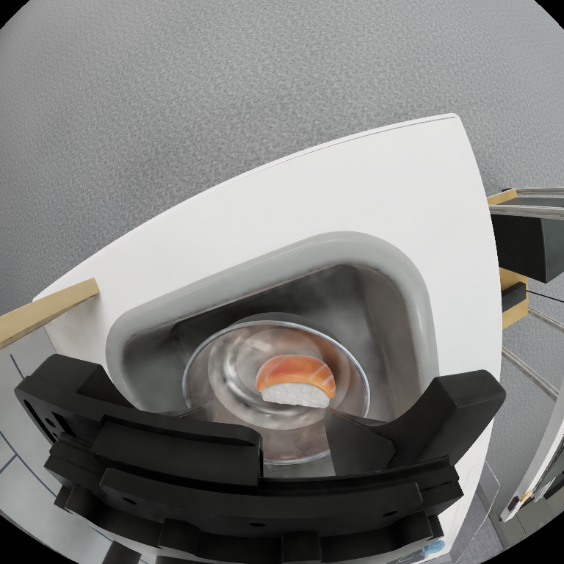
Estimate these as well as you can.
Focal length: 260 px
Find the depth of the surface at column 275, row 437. 18.3cm
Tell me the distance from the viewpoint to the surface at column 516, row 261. 47.4cm
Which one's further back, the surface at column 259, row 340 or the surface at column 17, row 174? the surface at column 17, row 174
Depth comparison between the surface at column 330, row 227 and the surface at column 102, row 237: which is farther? the surface at column 102, row 237
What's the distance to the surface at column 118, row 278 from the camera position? 11.6cm
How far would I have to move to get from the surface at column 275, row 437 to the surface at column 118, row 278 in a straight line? 16.3cm
